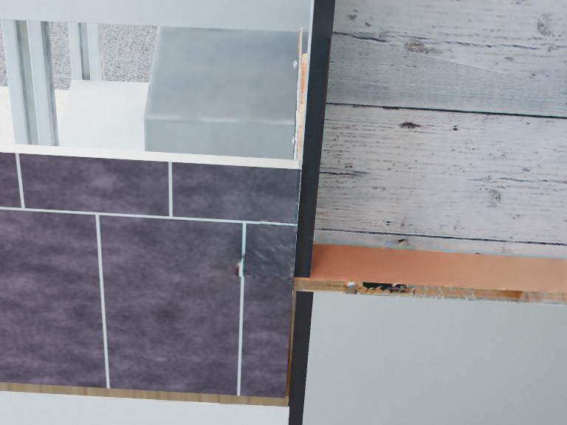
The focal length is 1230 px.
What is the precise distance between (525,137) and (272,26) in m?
0.42

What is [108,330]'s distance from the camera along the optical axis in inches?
34.67

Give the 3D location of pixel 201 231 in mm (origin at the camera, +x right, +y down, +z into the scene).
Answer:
(-54, 13, 818)

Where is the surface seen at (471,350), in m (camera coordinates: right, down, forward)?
(0.135, 0.099, 0.884)

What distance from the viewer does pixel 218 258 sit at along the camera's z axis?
0.83 meters

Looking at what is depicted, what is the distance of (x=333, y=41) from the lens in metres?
0.77

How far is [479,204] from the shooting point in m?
0.84

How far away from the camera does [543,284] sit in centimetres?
85.1

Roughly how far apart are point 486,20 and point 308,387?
314mm

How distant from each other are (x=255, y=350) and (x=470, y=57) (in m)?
0.27

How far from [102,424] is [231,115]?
50.2 cm

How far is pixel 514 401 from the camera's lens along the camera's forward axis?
917 millimetres

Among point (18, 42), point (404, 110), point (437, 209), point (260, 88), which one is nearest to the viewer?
point (404, 110)

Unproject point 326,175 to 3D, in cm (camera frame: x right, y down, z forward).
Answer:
(2.9, -2.5, 83.3)

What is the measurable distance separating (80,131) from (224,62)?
0.25 metres

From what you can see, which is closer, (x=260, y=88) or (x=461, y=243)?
(x=461, y=243)

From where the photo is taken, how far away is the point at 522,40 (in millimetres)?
761

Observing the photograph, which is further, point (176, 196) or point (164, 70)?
point (164, 70)

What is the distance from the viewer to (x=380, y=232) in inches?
33.97

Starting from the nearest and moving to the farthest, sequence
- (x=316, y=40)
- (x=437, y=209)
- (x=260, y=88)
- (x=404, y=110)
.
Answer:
(x=316, y=40) < (x=404, y=110) < (x=437, y=209) < (x=260, y=88)

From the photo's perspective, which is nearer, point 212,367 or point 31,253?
point 31,253

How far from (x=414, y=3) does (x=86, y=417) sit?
0.41 meters

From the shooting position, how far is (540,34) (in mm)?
757
